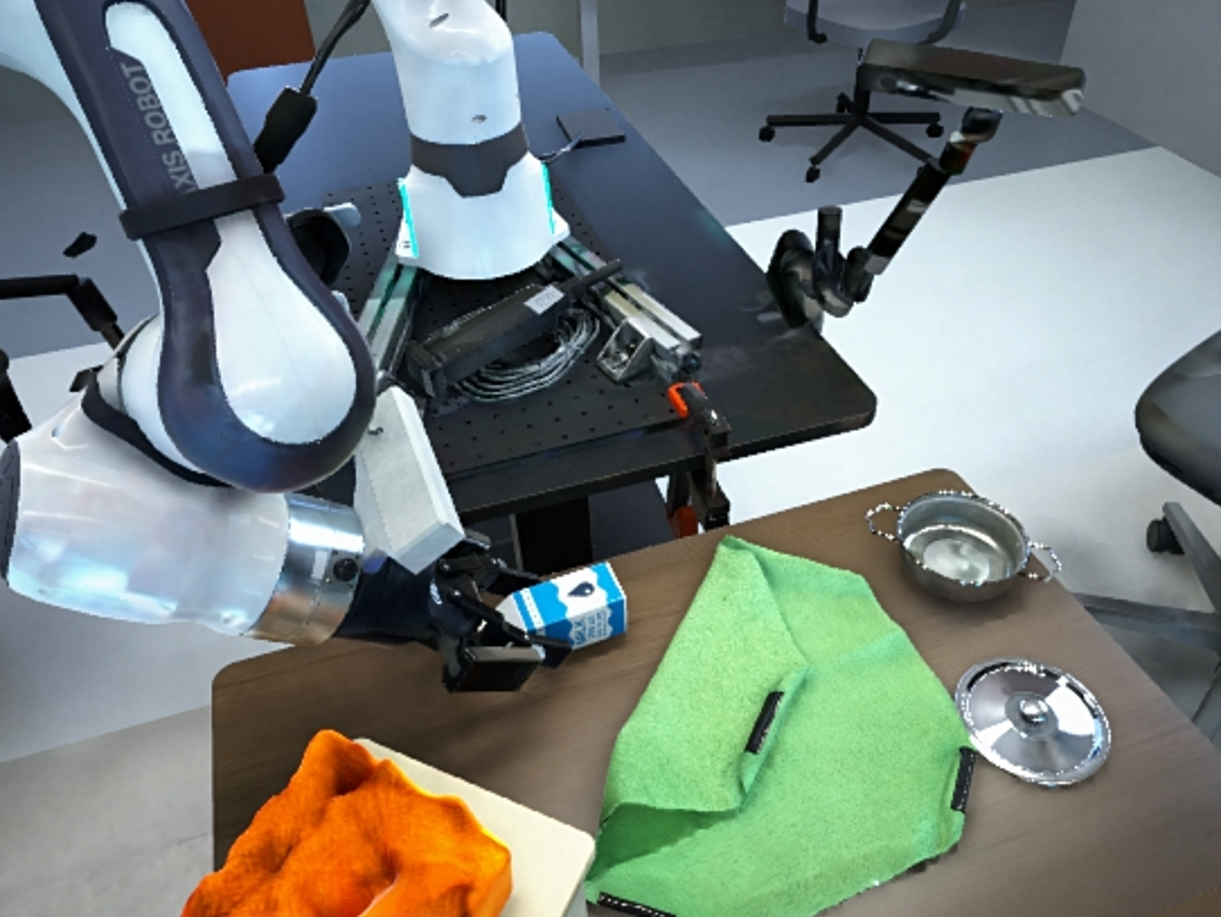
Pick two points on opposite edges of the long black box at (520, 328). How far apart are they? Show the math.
True size ≈ 9.5 cm
Edges: (506, 297), (547, 387)
Size in the image = √((547 − 506)² + (387 − 297)²) = 99 px
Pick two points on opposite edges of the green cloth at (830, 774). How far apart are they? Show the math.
True size ≈ 21.6 cm
Edges: (633, 709), (963, 819)
Size in the image = √((963 − 633)² + (819 − 709)²) = 348 px
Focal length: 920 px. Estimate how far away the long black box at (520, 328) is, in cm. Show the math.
Depth = focal length × true size ÷ size in the image = 920 × 9.5 ÷ 99 = 88.3 cm
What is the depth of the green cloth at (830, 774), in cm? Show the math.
Depth = focal length × true size ÷ size in the image = 920 × 21.6 ÷ 348 = 57.1 cm
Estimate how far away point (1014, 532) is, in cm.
72.6
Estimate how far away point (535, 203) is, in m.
0.951
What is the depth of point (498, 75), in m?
0.848
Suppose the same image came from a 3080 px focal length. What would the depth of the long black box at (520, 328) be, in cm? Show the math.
Depth = focal length × true size ÷ size in the image = 3080 × 9.5 ÷ 99 = 295.6 cm
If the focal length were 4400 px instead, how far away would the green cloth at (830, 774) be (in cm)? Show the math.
Depth = focal length × true size ÷ size in the image = 4400 × 21.6 ÷ 348 = 273.1 cm
